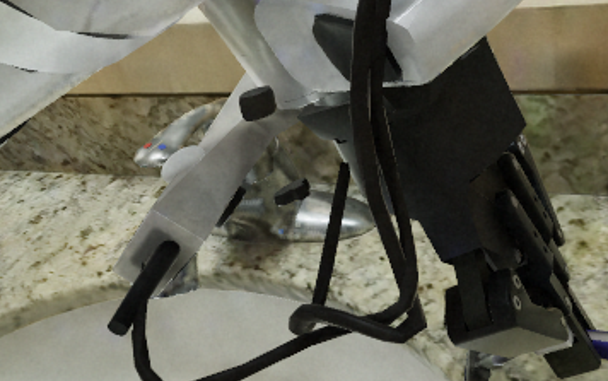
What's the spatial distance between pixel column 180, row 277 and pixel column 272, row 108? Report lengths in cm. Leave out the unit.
22.6
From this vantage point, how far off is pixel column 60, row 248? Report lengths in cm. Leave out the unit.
57.5
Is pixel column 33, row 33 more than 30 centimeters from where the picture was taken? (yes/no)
no
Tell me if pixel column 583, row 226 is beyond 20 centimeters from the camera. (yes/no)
yes
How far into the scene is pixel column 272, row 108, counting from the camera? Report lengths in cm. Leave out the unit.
20.5
